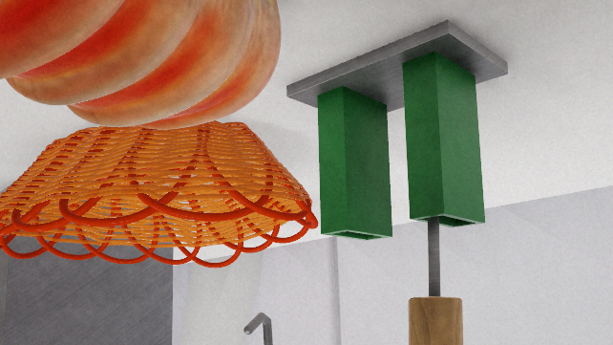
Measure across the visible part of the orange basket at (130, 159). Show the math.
Real size ≈ 14.0 cm
Opposite edges: (10, 185), (310, 198)
Size in pixels = √((310 − 10)² + (198 − 185)²) = 300 px
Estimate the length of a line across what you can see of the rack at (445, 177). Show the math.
Real size ≈ 6.3 cm
Opposite edges: (388, 44), (431, 216)
Size in pixels = √((431 − 388)² + (216 − 44)²) = 177 px
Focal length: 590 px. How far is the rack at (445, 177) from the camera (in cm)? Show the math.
Depth = focal length × real size ÷ size in pixels = 590 × 6.3 ÷ 177 = 21.0 cm
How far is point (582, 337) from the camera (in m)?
0.453
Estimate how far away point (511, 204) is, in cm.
50.5
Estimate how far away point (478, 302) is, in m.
0.520
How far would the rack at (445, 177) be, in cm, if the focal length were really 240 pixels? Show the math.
Depth = focal length × real size ÷ size in pixels = 240 × 6.3 ÷ 177 = 8.5 cm
